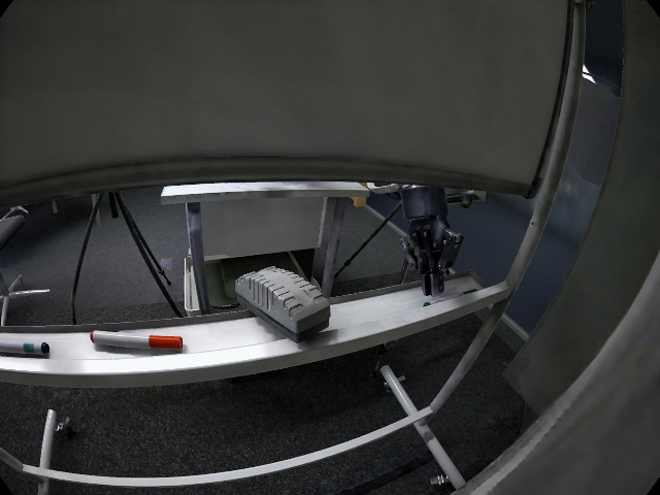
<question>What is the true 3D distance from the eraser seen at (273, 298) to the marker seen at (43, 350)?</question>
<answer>33.9cm</answer>
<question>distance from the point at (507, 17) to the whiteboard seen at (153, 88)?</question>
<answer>37.4cm</answer>
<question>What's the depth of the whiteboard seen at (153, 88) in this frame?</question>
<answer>14.3cm</answer>
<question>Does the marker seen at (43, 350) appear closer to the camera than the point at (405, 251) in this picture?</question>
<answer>yes</answer>
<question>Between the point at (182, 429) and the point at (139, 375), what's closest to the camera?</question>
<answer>the point at (139, 375)</answer>
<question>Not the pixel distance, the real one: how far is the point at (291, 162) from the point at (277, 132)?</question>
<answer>2.6cm</answer>
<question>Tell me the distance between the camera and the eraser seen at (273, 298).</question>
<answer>31.6cm</answer>
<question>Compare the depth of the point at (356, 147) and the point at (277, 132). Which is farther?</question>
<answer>the point at (356, 147)</answer>
